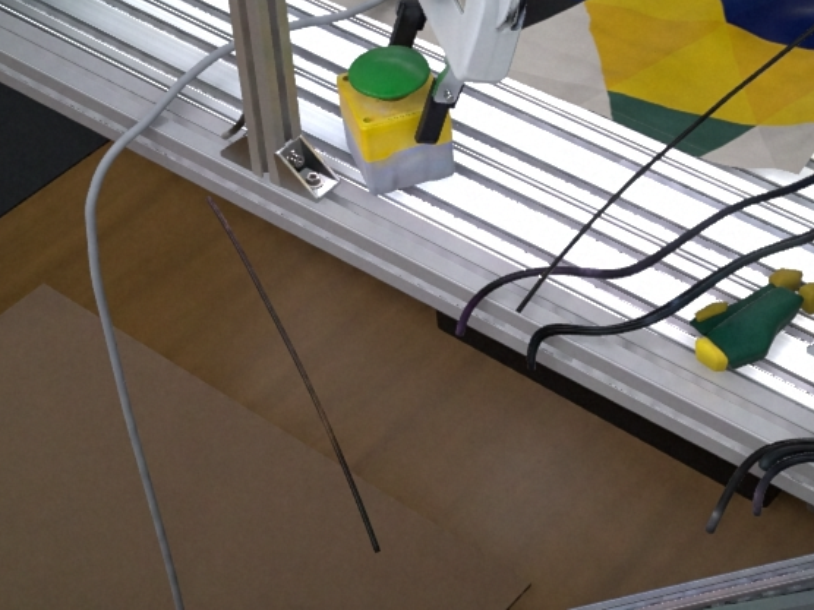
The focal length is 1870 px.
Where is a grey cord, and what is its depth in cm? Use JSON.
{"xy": [157, 515], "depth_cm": 173.4}
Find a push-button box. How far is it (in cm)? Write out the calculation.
Location: (391, 78)
Edges: (378, 46), (413, 185)
Span in pixels = √((413 − 378)² + (185 − 46)²) = 143 px
Actual span ≈ 10.8 cm
Distance from the camera = focal length × actual span / span in pixels = 1870 × 10.8 / 143 = 141.2 cm
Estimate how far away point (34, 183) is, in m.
2.557
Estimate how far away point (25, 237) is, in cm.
248.4
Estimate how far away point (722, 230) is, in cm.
136.4
